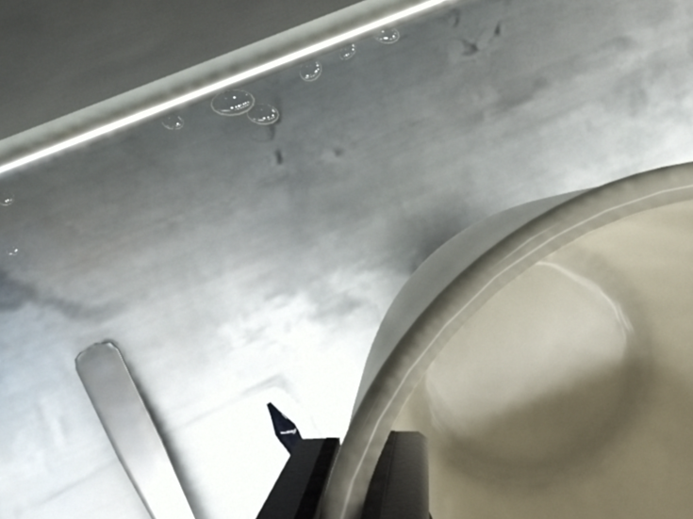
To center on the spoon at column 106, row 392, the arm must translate left.
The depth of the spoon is one hundred seventy millimetres.
